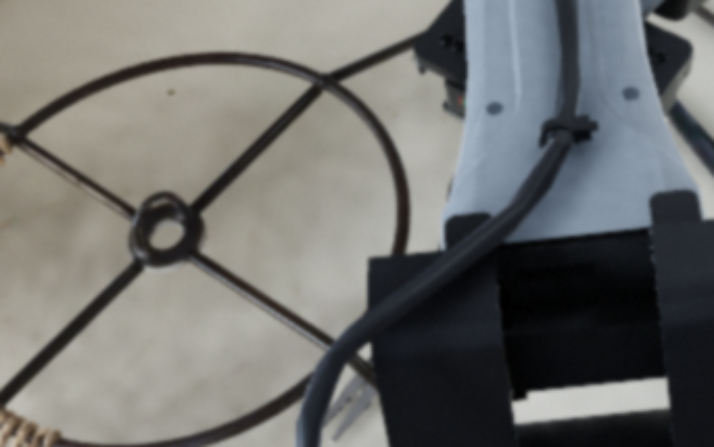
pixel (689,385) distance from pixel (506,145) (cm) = 7.3
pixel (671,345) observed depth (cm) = 32.7
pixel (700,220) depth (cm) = 33.3
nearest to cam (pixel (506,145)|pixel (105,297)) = pixel (506,145)
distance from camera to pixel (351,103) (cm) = 67.4
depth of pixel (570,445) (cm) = 37.6
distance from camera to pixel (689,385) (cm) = 33.1
